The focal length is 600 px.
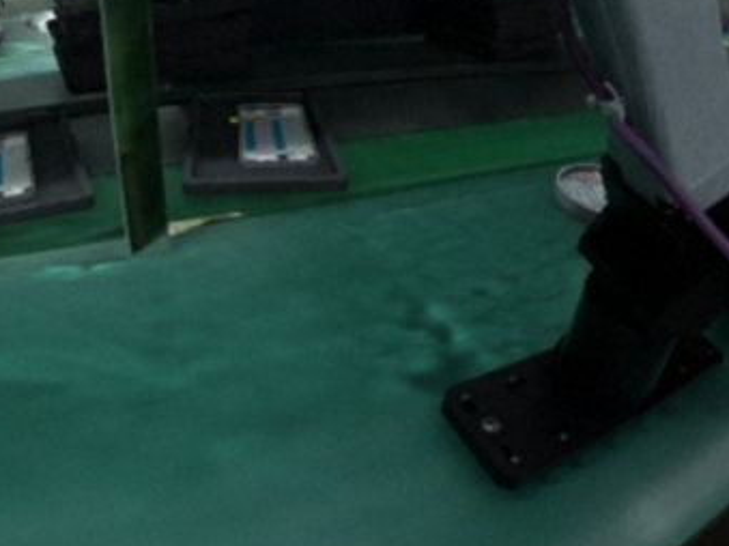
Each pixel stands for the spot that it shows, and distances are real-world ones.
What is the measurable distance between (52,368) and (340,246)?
0.767ft

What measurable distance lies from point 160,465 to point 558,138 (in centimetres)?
59.6

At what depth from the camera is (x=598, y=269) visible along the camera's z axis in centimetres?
31.5

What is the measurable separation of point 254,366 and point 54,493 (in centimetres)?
13.8

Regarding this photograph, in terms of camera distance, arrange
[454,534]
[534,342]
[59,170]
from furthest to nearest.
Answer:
[59,170] → [534,342] → [454,534]

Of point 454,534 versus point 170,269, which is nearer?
point 454,534

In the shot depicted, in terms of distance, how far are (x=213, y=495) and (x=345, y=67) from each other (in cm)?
73.8

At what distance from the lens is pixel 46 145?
56.6 centimetres

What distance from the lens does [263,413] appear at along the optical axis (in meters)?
0.321

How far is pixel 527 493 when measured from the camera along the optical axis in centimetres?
29.2

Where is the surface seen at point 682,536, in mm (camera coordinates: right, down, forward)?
(170, 140, 269)

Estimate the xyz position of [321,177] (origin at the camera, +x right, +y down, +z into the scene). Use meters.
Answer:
(-0.038, -0.085, 0.529)

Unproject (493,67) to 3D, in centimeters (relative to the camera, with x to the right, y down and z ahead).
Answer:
(22.1, -32.8, 93.7)

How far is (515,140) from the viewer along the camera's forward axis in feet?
2.232

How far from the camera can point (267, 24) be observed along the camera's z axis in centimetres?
95.6

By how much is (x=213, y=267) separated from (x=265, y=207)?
3.84 inches

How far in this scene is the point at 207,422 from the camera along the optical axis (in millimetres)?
310

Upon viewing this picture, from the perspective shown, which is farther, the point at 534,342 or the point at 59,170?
the point at 59,170

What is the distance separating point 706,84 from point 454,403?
200 millimetres

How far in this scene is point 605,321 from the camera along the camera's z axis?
0.296m

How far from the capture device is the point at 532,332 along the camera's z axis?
39.9 cm

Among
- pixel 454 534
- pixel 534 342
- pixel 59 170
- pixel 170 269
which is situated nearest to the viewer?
pixel 454 534
